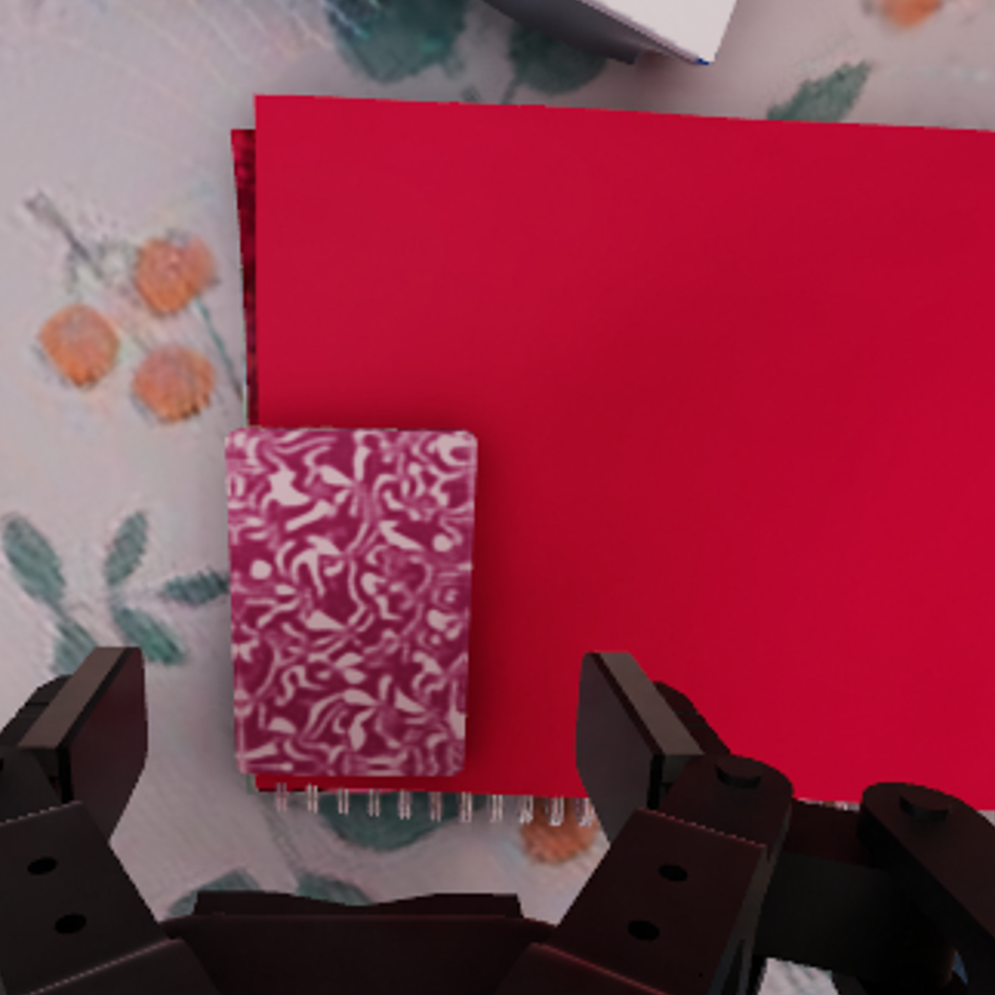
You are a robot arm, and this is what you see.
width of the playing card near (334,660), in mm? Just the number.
57
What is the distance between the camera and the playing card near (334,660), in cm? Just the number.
22.0
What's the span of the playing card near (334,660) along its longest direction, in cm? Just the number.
8.7
